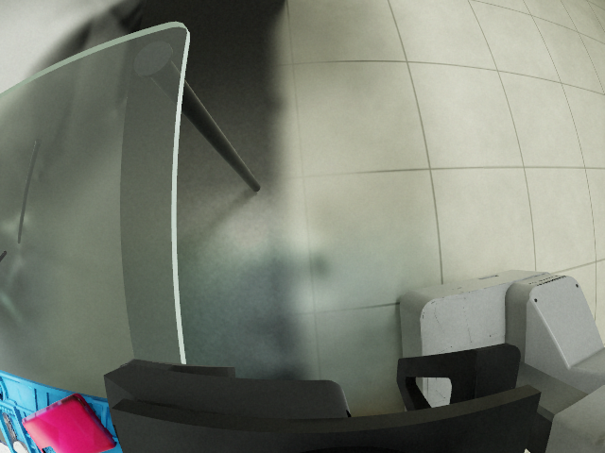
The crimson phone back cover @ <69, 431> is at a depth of 22 centimetres.
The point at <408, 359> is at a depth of 13 centimetres.
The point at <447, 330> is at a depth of 72 centimetres.
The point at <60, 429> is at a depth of 22 centimetres.
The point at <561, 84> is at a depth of 103 centimetres.
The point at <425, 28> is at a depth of 105 centimetres.
